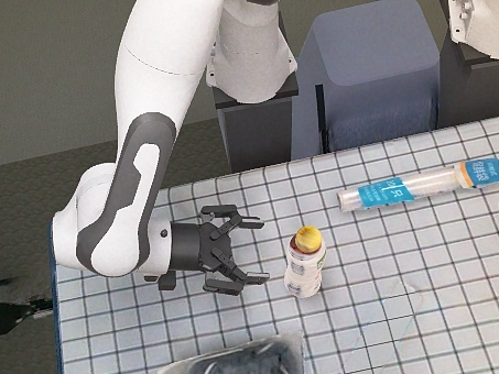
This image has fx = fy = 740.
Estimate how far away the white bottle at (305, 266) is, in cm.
118.8
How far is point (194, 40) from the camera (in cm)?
86.5
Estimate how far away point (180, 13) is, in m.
0.844
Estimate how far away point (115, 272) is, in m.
0.998
